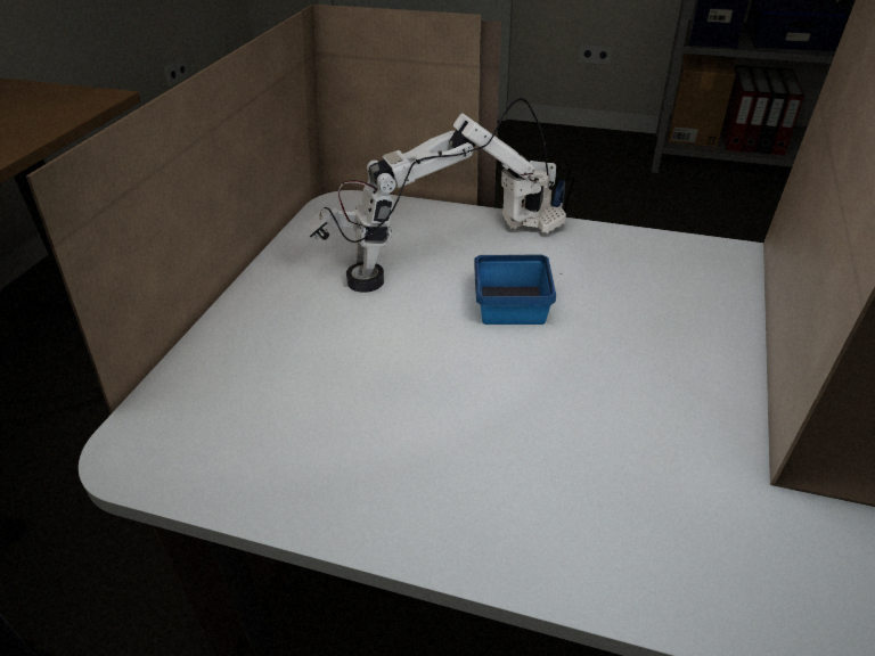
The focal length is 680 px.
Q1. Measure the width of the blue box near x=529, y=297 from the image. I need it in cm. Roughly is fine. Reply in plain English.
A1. A grasp on the blue box near x=529, y=297 requires a jaw opening of about 11 centimetres.

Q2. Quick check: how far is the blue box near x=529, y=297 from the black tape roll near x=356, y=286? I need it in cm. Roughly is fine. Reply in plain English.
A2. Taking depth into account, the blue box near x=529, y=297 and the black tape roll near x=356, y=286 are 28 centimetres apart.

